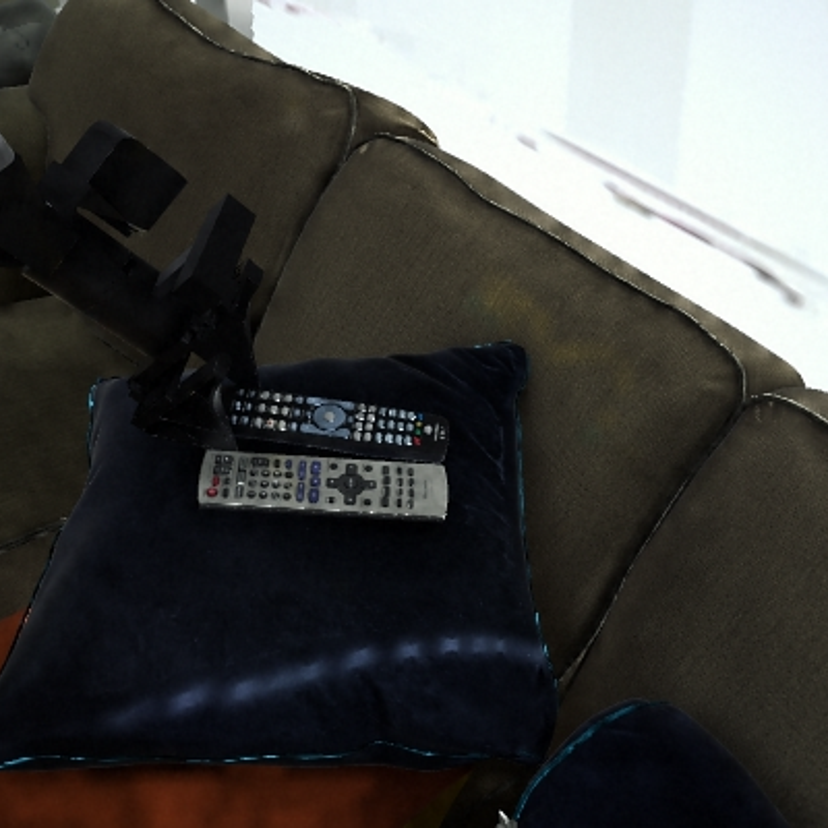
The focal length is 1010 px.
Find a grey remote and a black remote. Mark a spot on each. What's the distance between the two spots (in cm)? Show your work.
Grey remote: at (367, 485), depth ≈ 79.6 cm
Black remote: at (386, 441), depth ≈ 82.1 cm
Offset in the image plane ≈ 3.6 cm
Depth offset = 82.1 − 79.6 = 2.5 cm
Total distance = √(offset in the image plane² + depth offset²) = √(3.6² + 2.5²) = 4.4 cm
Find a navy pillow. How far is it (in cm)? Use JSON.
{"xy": [417, 675], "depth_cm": 73.2}
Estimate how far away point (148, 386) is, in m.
0.76
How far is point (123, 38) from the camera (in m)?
1.41
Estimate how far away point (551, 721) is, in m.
0.76
